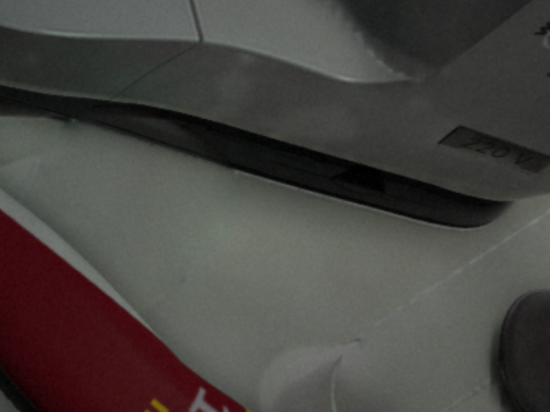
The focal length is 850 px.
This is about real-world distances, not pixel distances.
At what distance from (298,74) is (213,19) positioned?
3.8 cm

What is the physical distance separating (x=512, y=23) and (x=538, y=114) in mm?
59

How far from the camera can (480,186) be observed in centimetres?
39.8

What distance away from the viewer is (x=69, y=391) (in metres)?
0.31

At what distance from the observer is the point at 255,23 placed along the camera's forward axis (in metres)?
0.30

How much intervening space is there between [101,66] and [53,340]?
0.327 feet

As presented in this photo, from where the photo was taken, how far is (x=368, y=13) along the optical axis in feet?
1.07

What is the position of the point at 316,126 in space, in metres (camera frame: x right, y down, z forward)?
(0.017, -0.033, 0.350)

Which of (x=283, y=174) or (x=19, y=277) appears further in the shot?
(x=283, y=174)

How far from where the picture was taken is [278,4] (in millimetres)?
311

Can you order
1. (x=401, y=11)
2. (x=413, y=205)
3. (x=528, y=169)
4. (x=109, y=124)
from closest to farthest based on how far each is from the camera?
(x=401, y=11), (x=109, y=124), (x=528, y=169), (x=413, y=205)

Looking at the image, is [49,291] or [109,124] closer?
[49,291]

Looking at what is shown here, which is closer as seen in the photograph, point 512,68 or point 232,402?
point 512,68

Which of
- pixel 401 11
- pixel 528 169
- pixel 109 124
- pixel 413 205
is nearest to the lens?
pixel 401 11

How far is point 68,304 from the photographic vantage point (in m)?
0.31

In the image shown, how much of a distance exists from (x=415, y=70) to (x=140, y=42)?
0.10 meters

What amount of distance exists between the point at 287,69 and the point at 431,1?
0.196 ft

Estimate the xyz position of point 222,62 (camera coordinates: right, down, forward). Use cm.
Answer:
(-1.9, -5.2, 30.7)

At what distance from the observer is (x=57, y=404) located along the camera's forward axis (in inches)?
11.98

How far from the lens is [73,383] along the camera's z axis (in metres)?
0.31

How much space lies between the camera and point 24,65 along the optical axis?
0.29 m

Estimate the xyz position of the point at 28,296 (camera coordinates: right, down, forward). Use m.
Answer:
(-0.089, 0.033, 0.307)

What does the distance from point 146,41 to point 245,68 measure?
0.138 ft
